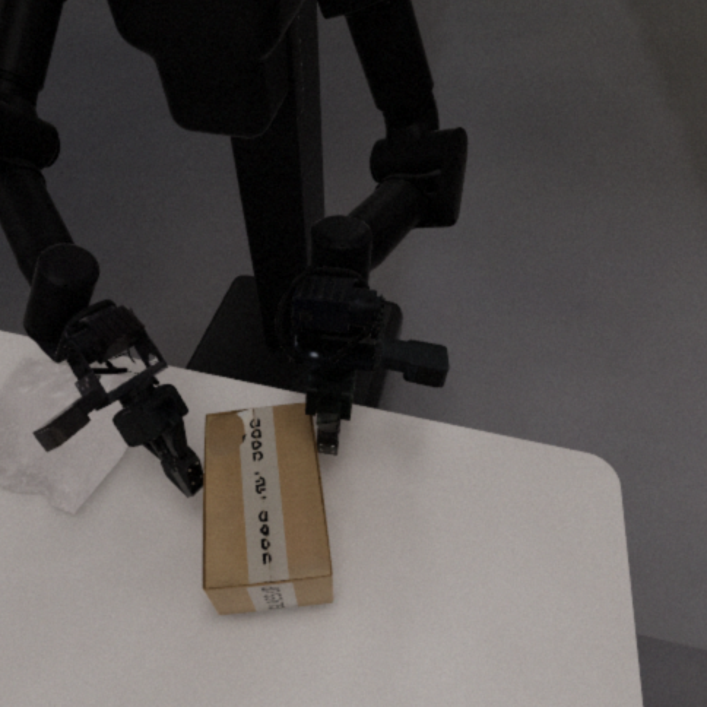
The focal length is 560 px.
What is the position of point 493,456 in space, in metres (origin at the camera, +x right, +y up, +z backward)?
(0.187, -0.140, -0.833)

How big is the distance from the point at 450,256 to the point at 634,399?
2.619 feet

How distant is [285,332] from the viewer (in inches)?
61.62

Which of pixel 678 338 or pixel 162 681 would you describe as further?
pixel 678 338

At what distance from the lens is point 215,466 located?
696 mm

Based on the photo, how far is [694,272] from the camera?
2206 millimetres

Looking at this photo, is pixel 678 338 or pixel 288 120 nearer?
pixel 288 120

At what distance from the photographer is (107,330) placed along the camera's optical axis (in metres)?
0.641

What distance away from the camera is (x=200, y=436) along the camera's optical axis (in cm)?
83.5

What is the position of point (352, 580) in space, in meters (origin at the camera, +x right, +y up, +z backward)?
(-0.007, -0.278, -0.724)

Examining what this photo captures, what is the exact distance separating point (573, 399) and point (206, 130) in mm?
1419

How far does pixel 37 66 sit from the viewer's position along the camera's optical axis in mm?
710

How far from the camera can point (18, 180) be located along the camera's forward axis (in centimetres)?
67.5

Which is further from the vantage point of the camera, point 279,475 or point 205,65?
point 205,65

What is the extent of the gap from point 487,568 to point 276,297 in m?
0.900

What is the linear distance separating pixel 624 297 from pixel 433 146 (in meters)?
1.581

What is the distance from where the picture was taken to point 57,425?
1.852 feet
